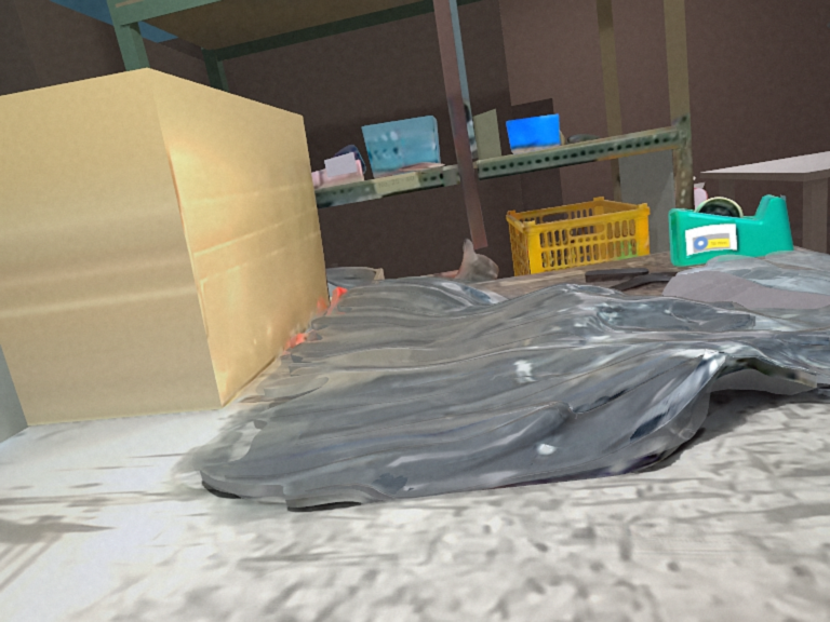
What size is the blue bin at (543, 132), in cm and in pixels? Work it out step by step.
True size ~ 10.8 cm
Edge pixels: (509, 137), (559, 128)
Size in pixels = sqrt((559 - 509)**2 + (137 - 128)**2) = 51 px
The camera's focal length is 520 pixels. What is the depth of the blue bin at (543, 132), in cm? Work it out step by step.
Depth = focal length * true size / size in pixels = 520 * 10.8 / 51 = 110.1 cm
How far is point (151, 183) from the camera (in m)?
0.617
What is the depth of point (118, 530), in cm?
45.7
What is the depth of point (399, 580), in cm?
35.0
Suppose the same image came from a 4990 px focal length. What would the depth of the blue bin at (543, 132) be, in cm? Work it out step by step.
Depth = focal length * true size / size in pixels = 4990 * 10.8 / 51 = 1056.7 cm
